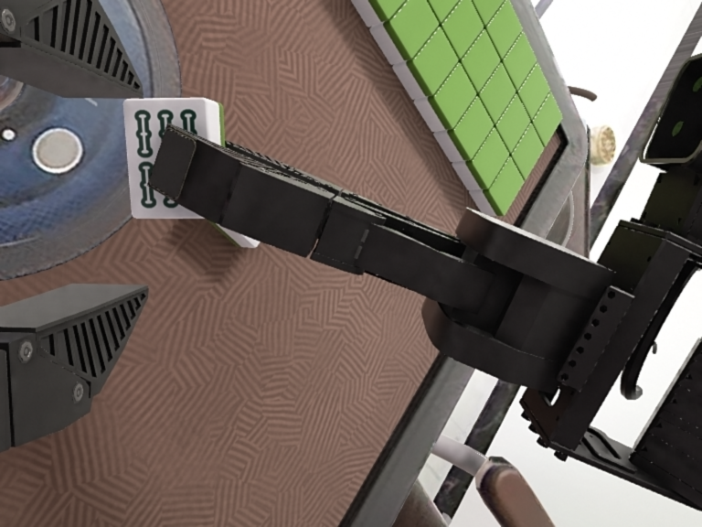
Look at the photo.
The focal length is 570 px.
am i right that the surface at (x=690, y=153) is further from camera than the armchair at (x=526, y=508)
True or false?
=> False.
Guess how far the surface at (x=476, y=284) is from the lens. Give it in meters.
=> 0.219
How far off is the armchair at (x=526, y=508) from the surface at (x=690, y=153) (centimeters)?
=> 67.1
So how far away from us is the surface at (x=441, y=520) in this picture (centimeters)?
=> 98.6
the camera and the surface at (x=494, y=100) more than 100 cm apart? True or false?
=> False.
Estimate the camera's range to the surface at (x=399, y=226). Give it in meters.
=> 0.233
